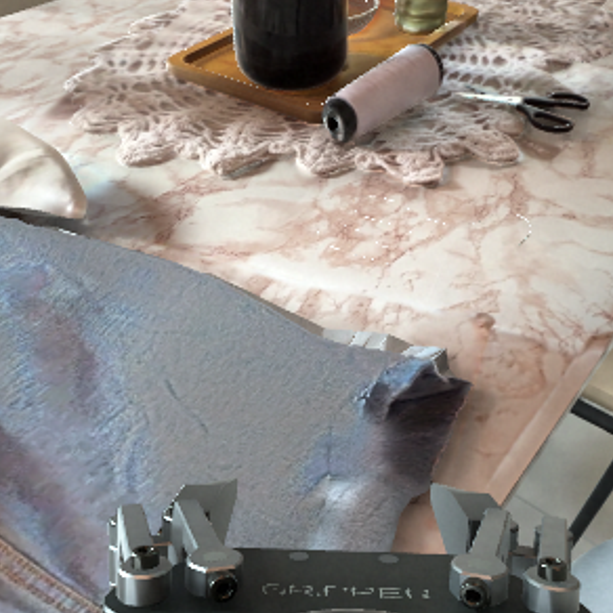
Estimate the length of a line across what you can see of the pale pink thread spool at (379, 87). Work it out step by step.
Physical span: about 4.5 cm
Edge pixels: (369, 71), (397, 115)
Span in the image = sqrt((397 - 369)^2 + (115 - 71)^2) = 52 px
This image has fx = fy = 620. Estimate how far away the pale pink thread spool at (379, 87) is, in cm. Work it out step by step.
Distance = focal length * physical span / span in the image = 620 * 4.5 / 52 = 53.7 cm
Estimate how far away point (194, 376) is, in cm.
36.4
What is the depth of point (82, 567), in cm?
28.7
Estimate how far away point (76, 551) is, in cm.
29.2
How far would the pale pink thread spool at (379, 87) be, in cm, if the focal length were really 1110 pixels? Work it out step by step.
Distance = focal length * physical span / span in the image = 1110 * 4.5 / 52 = 96.1 cm
